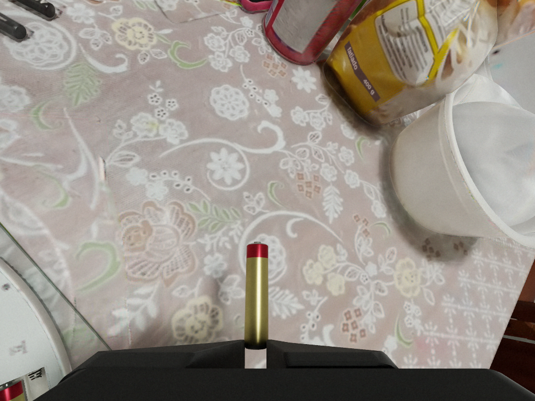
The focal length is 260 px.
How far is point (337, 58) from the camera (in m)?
0.276
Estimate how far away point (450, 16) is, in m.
0.205
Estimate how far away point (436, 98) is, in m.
0.243
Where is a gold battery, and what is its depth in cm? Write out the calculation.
Pixel: (255, 283)
Edge pixels: (245, 295), (268, 295)
Size in pixels = 268 − 245 = 23 px
True size ≈ 1.0 cm
Depth = focal length × true size ÷ size in pixels = 260 × 1.0 ÷ 23 = 11.3 cm
